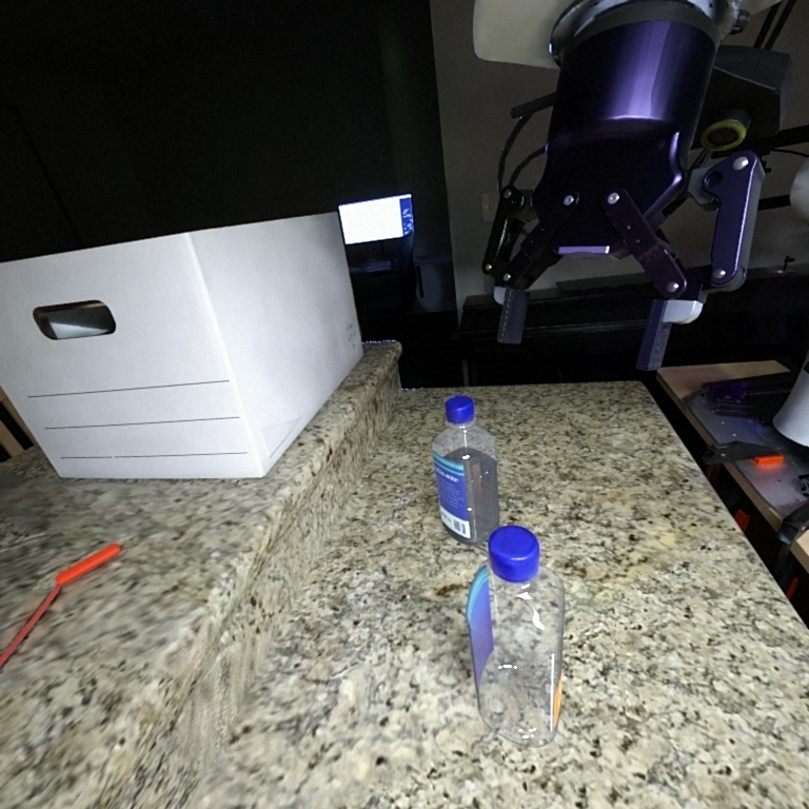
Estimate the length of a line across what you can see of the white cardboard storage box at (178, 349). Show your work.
Actual size ~ 26.3 cm
Edge pixels: (163, 235), (196, 478)
Size in pixels = sqrt((196 - 163)**2 + (478 - 235)**2) = 245 px
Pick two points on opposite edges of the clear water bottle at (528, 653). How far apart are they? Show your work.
Actual size ~ 5.8 cm
Edge pixels: (471, 651), (562, 655)
Size in pixels = sqrt((562 - 471)**2 + (655 - 651)**2) = 91 px
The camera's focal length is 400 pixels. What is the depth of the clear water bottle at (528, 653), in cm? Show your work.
Depth = focal length * actual size / size in pixels = 400 * 5.8 / 91 = 25.5 cm
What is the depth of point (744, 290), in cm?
144.9
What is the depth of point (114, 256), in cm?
36.8
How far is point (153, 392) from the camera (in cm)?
42.9
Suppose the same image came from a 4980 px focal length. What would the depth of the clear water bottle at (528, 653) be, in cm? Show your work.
Depth = focal length * actual size / size in pixels = 4980 * 5.8 / 91 = 317.4 cm
